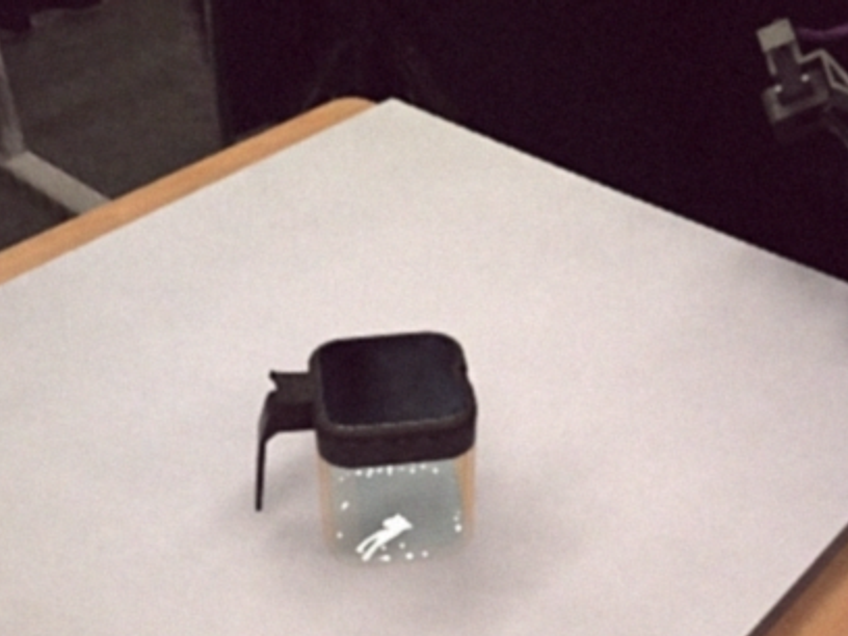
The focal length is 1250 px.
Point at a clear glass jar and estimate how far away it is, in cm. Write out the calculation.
Pixel: (402, 491)
Endpoints: (366, 336), (366, 567)
Span in pixels = 567 - 336 = 231 px
True span ~ 11.2 cm
Distance = focal length * true span / span in pixels = 1250 * 11.2 / 231 = 60.6 cm
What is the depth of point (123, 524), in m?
0.637
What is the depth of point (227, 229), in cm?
85.6
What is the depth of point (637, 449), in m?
0.680
